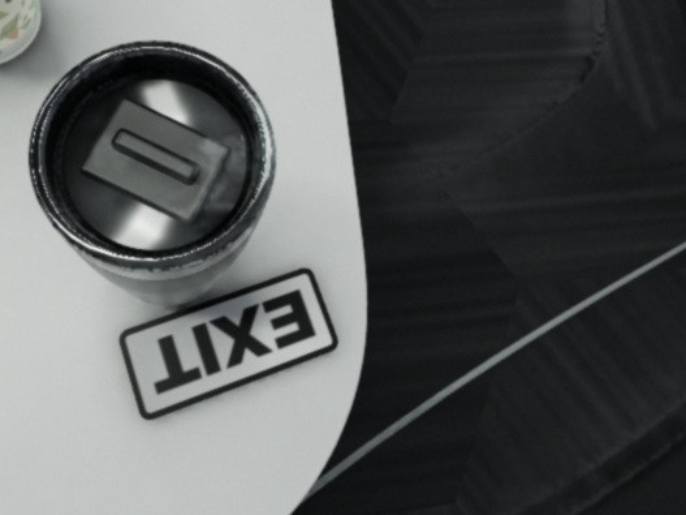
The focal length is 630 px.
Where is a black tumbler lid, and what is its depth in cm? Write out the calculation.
Pixel: (120, 138)
Opposite edges: (67, 241), (236, 71)
Size in pixels = √((236 − 67)² + (241 − 71)²) = 240 px
Real size ≈ 7.0 cm
Distance = focal length × real size / size in pixels = 630 × 7.0 / 240 = 18.4 cm
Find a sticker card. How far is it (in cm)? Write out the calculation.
Pixel: (251, 317)
Opposite edges: (129, 378), (326, 308)
Size in pixels = √((326 − 129)² + (378 − 308)²) = 209 px
Real size ≈ 10.0 cm
Distance = focal length × real size / size in pixels = 630 × 10.0 / 209 = 30.1 cm
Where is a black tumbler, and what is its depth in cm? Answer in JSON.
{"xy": [171, 280], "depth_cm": 19.2}
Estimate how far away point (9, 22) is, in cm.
30.8
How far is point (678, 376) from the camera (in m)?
1.05
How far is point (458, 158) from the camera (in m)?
1.12
